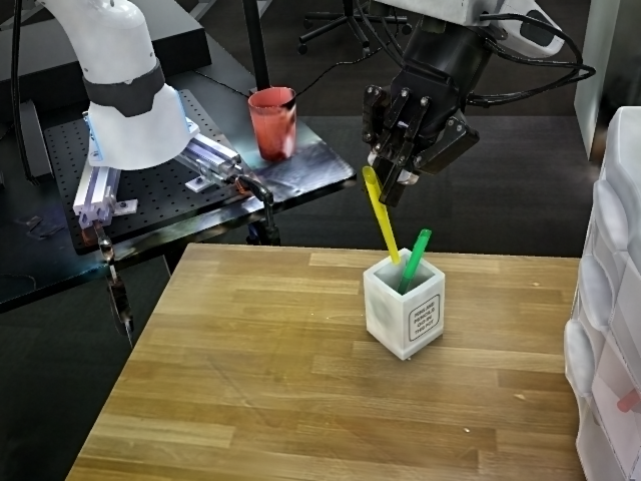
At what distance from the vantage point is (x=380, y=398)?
0.706m

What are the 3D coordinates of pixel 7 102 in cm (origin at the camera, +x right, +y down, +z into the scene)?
(-65.9, -29.0, 133.4)

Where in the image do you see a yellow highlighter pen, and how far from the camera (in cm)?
(388,233), 65.3 cm

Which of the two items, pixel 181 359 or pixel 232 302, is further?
pixel 232 302

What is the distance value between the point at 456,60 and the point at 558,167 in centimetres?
194.6

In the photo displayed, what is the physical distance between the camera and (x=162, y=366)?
2.538 feet

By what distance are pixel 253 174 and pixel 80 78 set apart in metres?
0.570

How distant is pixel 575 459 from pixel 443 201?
65.84 inches

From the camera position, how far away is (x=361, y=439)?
667mm

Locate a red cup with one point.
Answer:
(281, 131)

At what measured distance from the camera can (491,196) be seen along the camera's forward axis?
2.246 metres

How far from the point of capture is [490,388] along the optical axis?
702 millimetres

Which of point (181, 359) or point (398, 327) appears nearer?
point (398, 327)

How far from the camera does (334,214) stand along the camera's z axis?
225.3 centimetres

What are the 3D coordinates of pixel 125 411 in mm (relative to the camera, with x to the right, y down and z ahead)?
(-223, 196, 726)

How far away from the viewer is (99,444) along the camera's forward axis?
0.694 metres

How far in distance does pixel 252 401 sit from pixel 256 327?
0.115 meters

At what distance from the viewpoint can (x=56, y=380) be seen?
5.826ft

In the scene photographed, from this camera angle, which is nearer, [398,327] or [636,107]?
[636,107]
